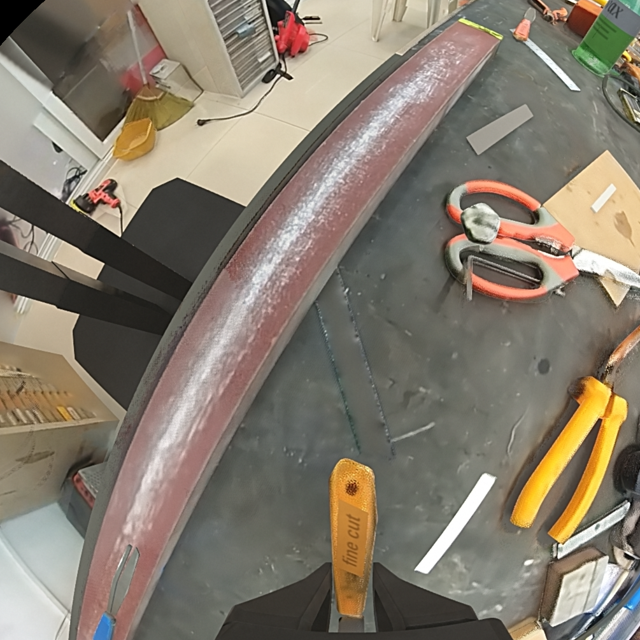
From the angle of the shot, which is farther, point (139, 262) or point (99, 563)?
point (139, 262)

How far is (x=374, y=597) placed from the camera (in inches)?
3.84

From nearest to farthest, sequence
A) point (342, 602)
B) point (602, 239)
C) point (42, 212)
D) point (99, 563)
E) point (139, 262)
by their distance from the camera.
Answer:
1. point (342, 602)
2. point (99, 563)
3. point (602, 239)
4. point (42, 212)
5. point (139, 262)

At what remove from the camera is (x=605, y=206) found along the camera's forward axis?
18.7 centimetres

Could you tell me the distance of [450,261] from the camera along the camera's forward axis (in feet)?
0.61

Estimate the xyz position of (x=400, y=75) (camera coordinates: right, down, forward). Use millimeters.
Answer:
(57, -199, 201)

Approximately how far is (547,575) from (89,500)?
1.07 m

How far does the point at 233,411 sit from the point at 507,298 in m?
0.18

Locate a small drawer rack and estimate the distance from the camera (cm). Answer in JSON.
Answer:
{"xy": [222, 21], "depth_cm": 78.9}

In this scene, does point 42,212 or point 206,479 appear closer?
point 206,479

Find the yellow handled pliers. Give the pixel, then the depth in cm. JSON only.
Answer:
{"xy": [594, 395], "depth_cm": 14.8}

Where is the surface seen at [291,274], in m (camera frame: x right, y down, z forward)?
(-0.016, -0.025, 0.176)

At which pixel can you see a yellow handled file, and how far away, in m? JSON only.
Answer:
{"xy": [349, 514], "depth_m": 0.114}

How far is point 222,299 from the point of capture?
17.8cm

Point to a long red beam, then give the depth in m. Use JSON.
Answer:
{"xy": [177, 451], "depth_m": 0.165}

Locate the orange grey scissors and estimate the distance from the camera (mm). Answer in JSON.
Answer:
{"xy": [588, 262], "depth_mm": 177}

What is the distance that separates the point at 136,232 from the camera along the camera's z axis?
0.80m

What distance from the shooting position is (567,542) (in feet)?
0.46

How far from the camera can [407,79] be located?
0.654ft

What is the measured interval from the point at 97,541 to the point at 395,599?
0.23m

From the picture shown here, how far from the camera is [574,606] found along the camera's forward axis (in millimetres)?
114
